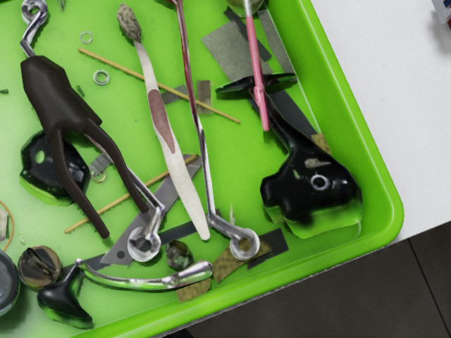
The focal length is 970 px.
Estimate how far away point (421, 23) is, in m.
0.779
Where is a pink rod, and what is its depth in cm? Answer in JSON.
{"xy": [263, 110], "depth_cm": 70.3}
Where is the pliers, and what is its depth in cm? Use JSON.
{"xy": [46, 84], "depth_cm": 67.8}
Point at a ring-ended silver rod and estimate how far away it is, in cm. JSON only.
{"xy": [134, 234], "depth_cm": 67.9}
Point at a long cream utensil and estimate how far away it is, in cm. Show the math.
Pixel: (127, 17)
Edges: (121, 2), (202, 239)
Size in the image = √((202 - 121)² + (239 - 2)²) = 250 px
True size ≈ 18.4 cm
Distance = focal length · true size / size in the image = 970 · 18.4 / 250 = 71.4 cm
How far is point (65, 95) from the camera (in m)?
0.679
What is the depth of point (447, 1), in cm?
69.2
